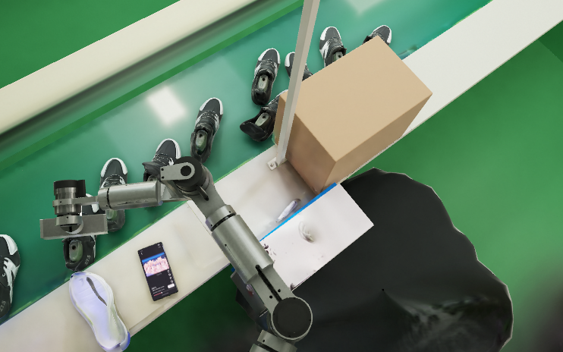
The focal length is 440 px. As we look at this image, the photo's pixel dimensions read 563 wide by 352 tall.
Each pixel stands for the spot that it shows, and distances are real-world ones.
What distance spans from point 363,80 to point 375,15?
642mm

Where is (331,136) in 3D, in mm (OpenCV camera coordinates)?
(140, -111, 1232)

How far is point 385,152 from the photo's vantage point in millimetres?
2292

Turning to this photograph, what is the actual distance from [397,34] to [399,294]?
104.8 centimetres

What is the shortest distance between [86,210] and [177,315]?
74.7 centimetres

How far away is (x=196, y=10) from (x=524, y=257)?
1888mm

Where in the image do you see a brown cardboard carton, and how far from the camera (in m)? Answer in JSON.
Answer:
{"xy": [334, 126], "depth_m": 1.244}

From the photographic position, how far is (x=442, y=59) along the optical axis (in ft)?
5.62

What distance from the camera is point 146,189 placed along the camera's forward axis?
902mm

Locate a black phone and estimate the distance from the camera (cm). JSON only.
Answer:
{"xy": [154, 278], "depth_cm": 129.4}

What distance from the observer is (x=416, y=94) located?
4.307ft

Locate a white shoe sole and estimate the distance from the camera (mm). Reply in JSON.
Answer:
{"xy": [112, 325], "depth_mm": 1209}

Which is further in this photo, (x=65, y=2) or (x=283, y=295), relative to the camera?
(x=65, y=2)

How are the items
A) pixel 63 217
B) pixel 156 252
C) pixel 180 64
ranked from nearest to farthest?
pixel 63 217 → pixel 156 252 → pixel 180 64

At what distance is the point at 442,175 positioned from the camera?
2.28 m

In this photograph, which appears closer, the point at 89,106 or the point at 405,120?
the point at 405,120

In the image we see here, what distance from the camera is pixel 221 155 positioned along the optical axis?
1517 millimetres

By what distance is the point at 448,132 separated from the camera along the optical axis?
2377 millimetres

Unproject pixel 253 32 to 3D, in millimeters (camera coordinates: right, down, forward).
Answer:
(-110, -558, 1721)

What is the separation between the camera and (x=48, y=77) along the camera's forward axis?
1512 millimetres
